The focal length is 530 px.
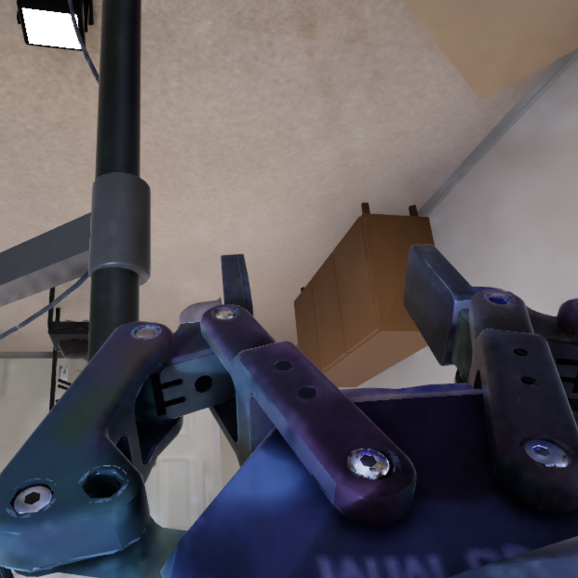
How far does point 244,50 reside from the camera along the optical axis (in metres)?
1.929

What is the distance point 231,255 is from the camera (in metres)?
0.161

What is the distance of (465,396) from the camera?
0.330 feet

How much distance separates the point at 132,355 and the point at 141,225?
8.19 inches

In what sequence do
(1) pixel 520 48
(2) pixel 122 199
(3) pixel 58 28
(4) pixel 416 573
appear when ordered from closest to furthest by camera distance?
1. (4) pixel 416 573
2. (2) pixel 122 199
3. (1) pixel 520 48
4. (3) pixel 58 28

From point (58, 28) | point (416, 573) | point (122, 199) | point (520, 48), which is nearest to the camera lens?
point (416, 573)

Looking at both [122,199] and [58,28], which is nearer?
[122,199]

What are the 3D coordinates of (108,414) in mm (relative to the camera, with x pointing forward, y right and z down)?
(90, -32, 22)

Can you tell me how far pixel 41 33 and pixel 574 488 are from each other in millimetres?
1871

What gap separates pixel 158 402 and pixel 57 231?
24.1cm

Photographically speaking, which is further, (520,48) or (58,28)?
(58,28)

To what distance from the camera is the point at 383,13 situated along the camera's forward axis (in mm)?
1870

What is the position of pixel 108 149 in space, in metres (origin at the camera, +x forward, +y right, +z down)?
(0.315, -0.110, -0.083)

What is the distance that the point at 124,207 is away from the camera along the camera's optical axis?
0.297 m

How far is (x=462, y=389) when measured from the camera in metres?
0.104

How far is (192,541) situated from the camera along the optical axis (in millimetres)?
70

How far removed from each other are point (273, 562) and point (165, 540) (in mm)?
19

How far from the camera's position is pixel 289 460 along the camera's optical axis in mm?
84

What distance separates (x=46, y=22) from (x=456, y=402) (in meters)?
1.817

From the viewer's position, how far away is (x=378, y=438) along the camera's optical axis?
7.9 cm

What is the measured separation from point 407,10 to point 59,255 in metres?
1.875

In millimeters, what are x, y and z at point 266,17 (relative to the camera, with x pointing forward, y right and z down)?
(1818, -86, -893)
